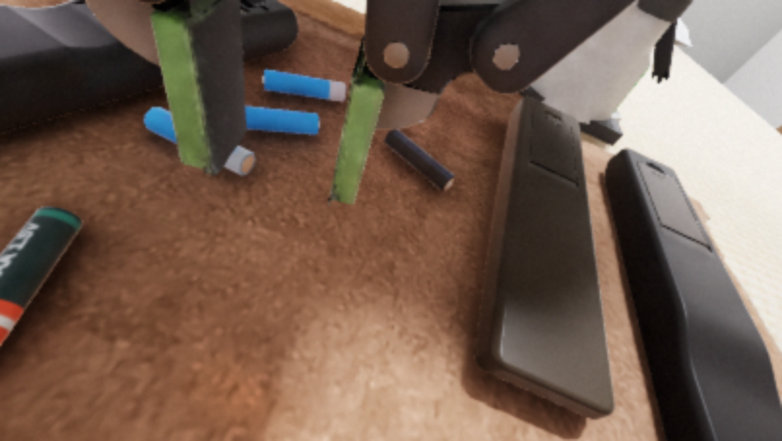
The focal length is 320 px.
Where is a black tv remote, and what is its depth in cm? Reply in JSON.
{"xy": [680, 305], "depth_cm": 13.6}
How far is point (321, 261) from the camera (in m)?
0.12
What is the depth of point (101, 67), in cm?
12.9
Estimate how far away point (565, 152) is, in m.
0.20
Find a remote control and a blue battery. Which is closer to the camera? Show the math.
Remote control: at (536, 204), depth ~ 15.6 cm
Blue battery: at (319, 88), depth ~ 18.0 cm
Depths: 15.6 < 18.0
Closer to the camera: remote control
